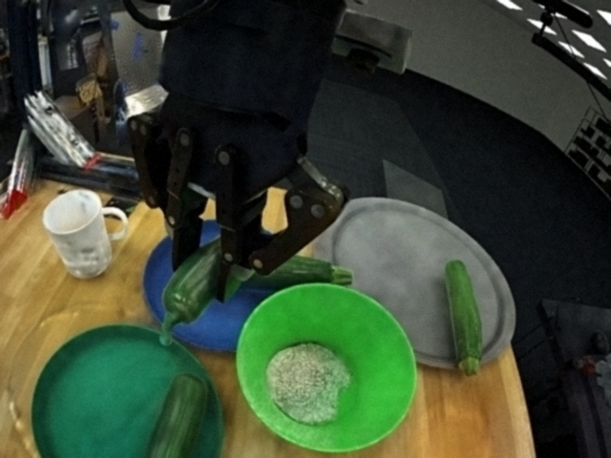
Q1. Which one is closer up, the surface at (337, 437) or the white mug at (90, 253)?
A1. surface at (337, 437)

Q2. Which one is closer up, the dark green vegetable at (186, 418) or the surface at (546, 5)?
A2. dark green vegetable at (186, 418)

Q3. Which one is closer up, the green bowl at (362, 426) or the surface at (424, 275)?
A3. green bowl at (362, 426)

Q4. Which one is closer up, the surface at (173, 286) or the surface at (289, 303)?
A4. surface at (173, 286)

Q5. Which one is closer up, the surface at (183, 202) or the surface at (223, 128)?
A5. surface at (223, 128)

